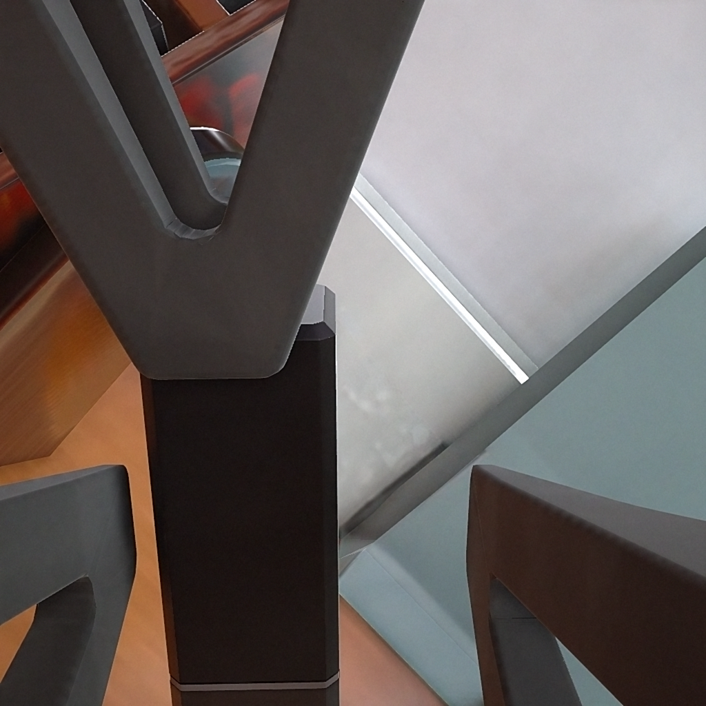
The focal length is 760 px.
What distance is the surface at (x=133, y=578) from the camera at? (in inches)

3.6

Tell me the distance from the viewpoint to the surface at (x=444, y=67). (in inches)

16.4

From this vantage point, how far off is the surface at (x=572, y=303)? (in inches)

17.1

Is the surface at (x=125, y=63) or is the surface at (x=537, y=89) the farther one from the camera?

surface at (x=537, y=89)

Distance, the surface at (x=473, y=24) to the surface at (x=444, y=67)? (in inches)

1.1

